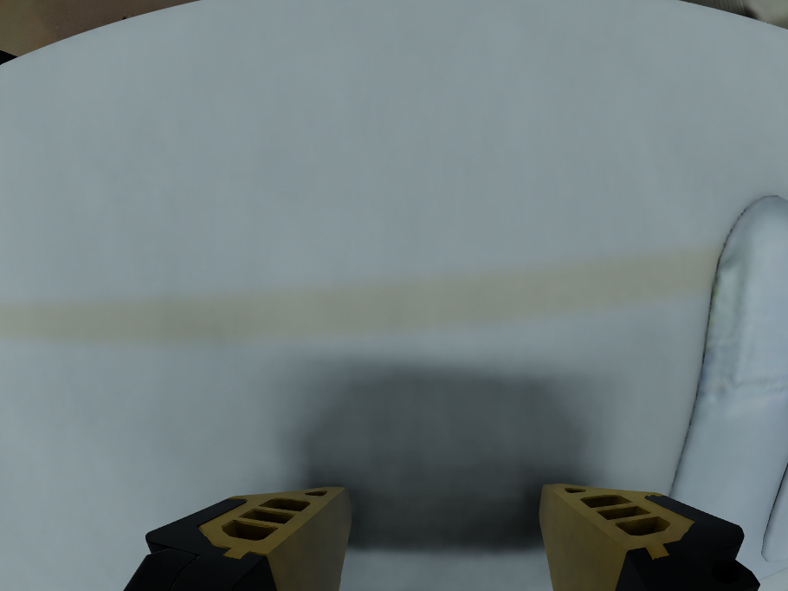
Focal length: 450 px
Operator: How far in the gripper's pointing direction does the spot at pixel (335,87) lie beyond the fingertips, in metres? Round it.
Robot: 0.01 metres.
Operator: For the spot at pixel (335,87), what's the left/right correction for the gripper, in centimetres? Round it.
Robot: Left: 3 centimetres.
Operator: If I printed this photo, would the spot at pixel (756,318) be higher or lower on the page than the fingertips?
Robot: Higher.
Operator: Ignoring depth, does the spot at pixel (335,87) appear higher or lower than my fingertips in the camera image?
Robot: Higher.
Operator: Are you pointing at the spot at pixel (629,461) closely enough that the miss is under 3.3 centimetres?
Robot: Nope.
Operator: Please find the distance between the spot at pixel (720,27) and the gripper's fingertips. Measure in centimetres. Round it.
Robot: 18 centimetres.
